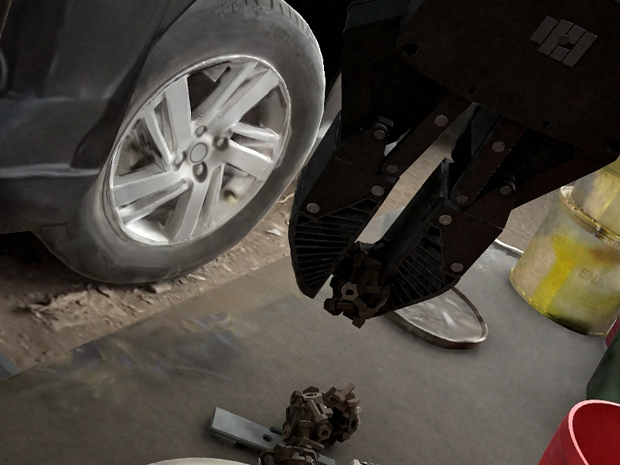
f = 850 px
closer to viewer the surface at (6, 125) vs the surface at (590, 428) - The surface at (590, 428).
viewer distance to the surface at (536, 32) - 0.220 m.
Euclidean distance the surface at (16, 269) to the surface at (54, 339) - 0.205 m.
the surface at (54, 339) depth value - 1.489 m.
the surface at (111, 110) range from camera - 1.263 m.
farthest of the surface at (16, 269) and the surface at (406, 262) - The surface at (16, 269).
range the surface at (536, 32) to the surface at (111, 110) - 1.109 m.
